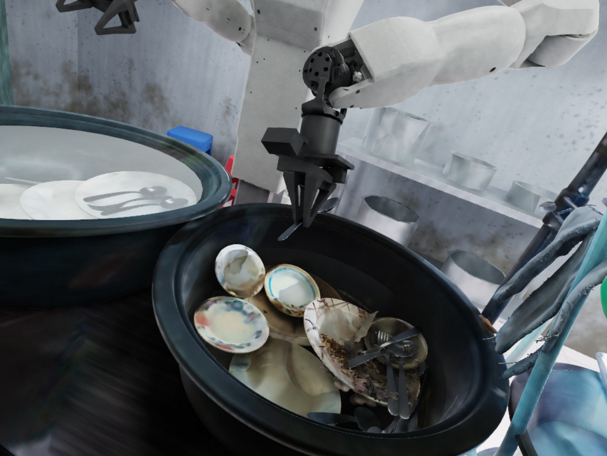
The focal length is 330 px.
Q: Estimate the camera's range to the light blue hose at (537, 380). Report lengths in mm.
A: 346
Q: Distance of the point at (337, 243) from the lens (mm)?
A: 741
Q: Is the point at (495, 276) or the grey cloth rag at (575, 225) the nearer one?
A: grey cloth rag at (575, 225)
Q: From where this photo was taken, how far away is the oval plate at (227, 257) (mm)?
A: 616
